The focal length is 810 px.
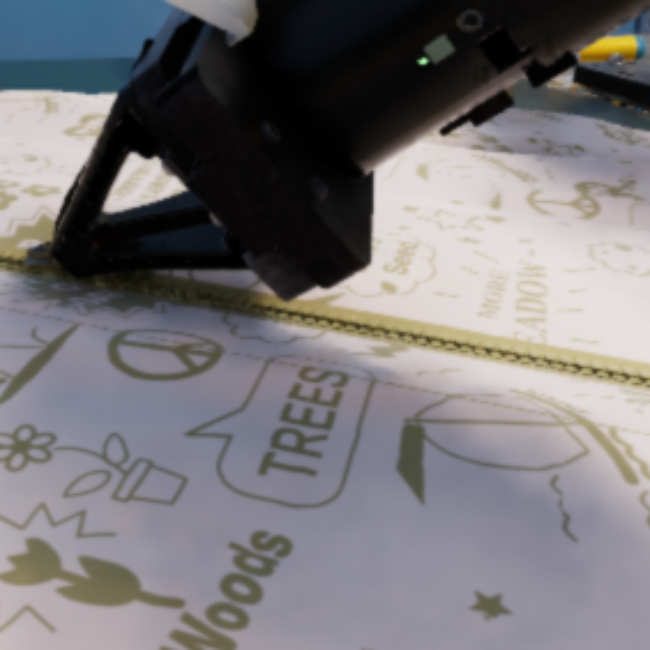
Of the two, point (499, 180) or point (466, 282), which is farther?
point (499, 180)

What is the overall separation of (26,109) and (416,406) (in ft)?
1.07

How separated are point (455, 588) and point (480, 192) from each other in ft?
0.78

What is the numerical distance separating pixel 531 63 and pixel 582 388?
0.09 metres

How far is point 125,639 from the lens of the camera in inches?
5.41

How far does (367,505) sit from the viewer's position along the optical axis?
0.548ft

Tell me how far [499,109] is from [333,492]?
0.11m

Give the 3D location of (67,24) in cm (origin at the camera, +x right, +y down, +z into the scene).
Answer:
(-22.1, -25.9, 67.3)

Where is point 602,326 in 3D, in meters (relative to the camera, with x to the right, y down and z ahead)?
(0.085, 0.000, 0.252)

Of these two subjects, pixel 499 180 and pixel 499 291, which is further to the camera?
pixel 499 180

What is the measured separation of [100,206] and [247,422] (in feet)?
0.29

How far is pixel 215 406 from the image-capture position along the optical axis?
0.619ft

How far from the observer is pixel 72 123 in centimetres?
41.1

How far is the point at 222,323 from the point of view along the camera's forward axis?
23.6 cm

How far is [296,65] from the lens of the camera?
0.622 ft

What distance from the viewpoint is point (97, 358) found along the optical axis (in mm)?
201

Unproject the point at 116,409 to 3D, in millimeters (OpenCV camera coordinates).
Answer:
(-49, 20, 187)

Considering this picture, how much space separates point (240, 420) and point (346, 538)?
4.0 centimetres

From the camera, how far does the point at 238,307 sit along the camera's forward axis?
251 millimetres

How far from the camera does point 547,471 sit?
0.580ft
